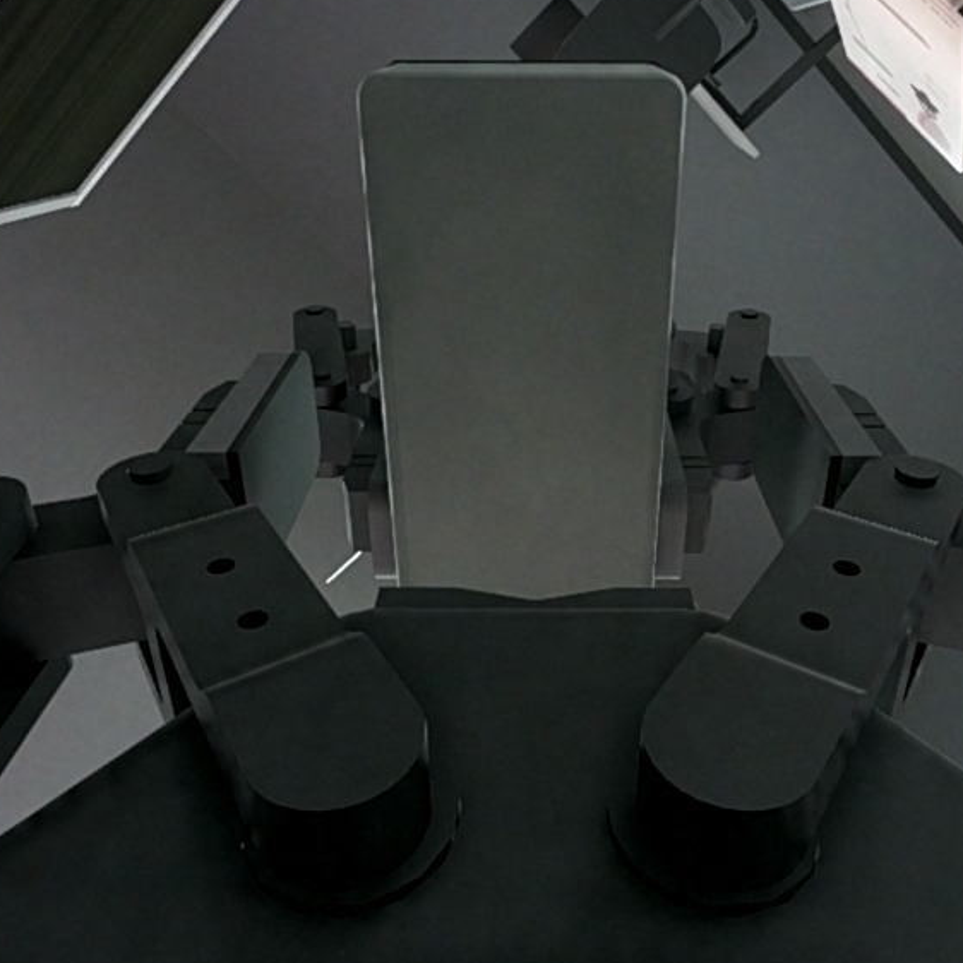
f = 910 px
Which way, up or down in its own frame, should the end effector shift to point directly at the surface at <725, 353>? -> It's down in the gripper's frame.
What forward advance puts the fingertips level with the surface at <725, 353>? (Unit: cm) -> 7.6 centimetres from the fingertips.
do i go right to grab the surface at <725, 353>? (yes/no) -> yes
